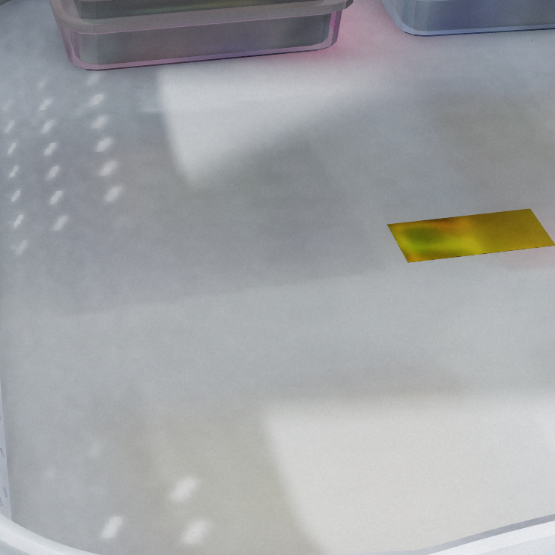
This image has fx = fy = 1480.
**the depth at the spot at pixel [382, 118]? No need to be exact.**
The spot at pixel [382, 118] sits 17in from the camera.

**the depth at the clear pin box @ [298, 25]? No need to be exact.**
The clear pin box @ [298, 25] sits 18in from the camera.

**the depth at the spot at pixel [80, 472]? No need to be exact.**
The spot at pixel [80, 472] sits 12in from the camera.

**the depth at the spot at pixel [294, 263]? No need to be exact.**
The spot at pixel [294, 263] sits 15in from the camera.

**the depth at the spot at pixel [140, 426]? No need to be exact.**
The spot at pixel [140, 426] sits 13in from the camera.

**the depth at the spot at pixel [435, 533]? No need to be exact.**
The spot at pixel [435, 533] sits 12in from the camera.

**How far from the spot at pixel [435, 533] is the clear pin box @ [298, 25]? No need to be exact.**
The segment joining the clear pin box @ [298, 25] and the spot at pixel [435, 533] has a length of 8in.

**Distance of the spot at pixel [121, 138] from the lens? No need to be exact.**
In this image, the depth of the spot at pixel [121, 138] is roughly 16in.

